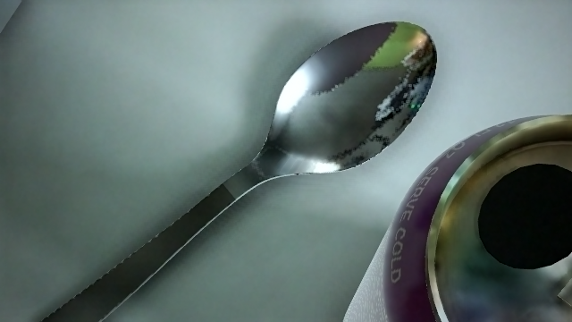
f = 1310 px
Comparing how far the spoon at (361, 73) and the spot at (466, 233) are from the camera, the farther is the spoon at (361, 73).
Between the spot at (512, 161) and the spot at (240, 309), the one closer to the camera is the spot at (512, 161).
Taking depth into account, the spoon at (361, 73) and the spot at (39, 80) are 8.8cm apart.
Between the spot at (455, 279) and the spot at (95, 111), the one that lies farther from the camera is the spot at (95, 111).
